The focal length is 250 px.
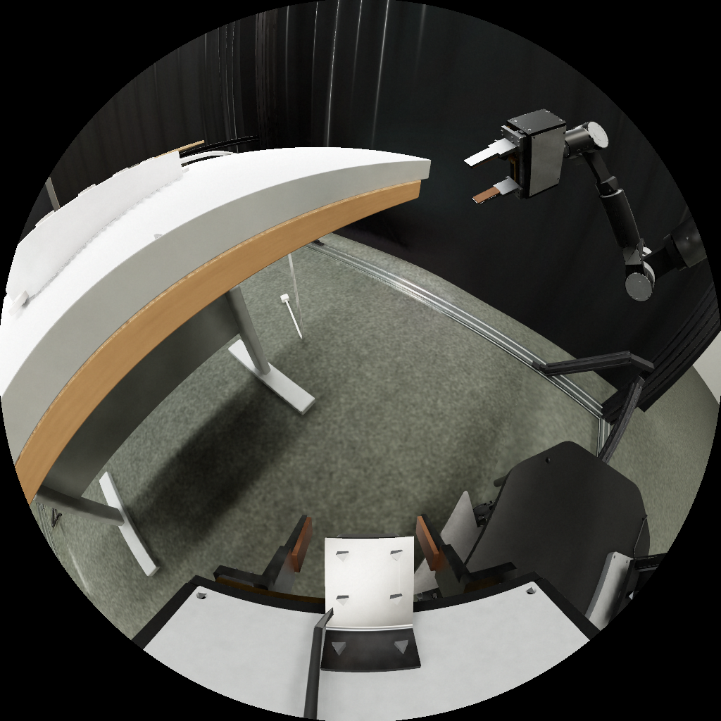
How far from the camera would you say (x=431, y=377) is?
0.801 meters

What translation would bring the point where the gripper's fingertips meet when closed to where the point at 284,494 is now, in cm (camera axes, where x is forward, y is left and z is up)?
(41.2, 19.9, -23.0)

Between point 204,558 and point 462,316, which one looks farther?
point 462,316

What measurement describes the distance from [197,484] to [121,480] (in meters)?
0.346

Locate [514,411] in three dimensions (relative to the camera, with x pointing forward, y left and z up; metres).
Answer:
(0.728, -0.525, -0.174)

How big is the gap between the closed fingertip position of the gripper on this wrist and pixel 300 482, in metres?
0.506

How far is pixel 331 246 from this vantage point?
4.171ft

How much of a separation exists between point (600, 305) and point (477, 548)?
42.61 inches

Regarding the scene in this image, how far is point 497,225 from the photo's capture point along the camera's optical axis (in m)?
0.830

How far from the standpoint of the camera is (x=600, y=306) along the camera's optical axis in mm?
694

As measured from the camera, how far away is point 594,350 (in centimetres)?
80.1

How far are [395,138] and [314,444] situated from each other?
4.239 ft

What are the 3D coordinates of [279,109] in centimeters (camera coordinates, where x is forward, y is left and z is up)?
(91.2, 49.4, 153.7)

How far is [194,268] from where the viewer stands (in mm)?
69

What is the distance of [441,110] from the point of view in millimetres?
618

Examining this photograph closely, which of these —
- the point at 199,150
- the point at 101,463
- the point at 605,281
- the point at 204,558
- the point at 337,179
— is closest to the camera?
the point at 337,179

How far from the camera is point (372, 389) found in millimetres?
767

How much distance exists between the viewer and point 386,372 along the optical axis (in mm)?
808

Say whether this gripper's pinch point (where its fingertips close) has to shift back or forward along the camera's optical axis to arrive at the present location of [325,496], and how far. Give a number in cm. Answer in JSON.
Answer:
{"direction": "forward", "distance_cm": 41.8}

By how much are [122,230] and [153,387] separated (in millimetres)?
538

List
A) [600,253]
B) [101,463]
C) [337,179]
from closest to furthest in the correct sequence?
[337,179], [101,463], [600,253]

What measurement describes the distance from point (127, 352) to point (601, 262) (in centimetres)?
122.3

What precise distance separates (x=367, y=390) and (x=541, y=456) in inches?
20.83

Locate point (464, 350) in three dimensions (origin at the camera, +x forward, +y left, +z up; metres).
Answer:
(0.881, -0.390, 0.038)

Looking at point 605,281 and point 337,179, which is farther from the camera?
point 605,281

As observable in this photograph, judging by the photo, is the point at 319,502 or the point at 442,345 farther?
the point at 442,345

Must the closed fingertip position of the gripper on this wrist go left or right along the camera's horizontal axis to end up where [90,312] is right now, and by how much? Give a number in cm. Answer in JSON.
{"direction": "left", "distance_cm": 8.2}
